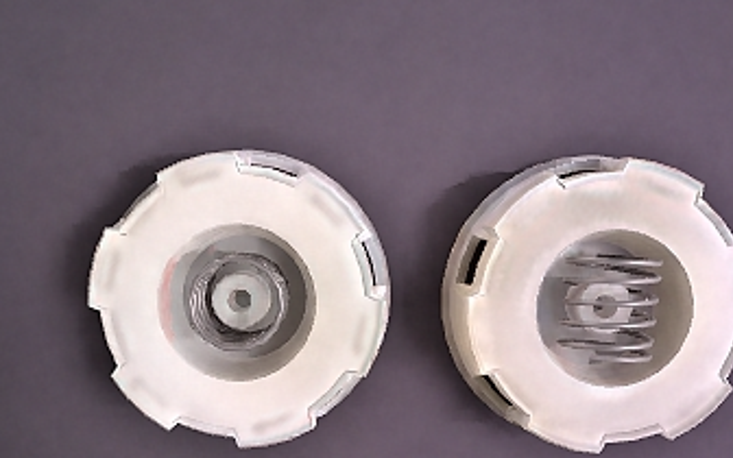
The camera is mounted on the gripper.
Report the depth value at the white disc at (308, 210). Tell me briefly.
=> I'd say 5.8 inches.
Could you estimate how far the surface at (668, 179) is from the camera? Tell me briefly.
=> Roughly 5.9 inches from the viewpoint.
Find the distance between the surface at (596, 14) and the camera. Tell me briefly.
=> 6.6 inches or so.
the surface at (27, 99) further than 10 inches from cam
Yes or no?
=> No
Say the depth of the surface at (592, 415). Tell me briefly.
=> Estimated at 5.9 inches.
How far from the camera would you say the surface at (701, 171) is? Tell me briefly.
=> Somewhere near 6.6 inches.
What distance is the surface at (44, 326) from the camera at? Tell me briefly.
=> 6.3 inches, roughly.
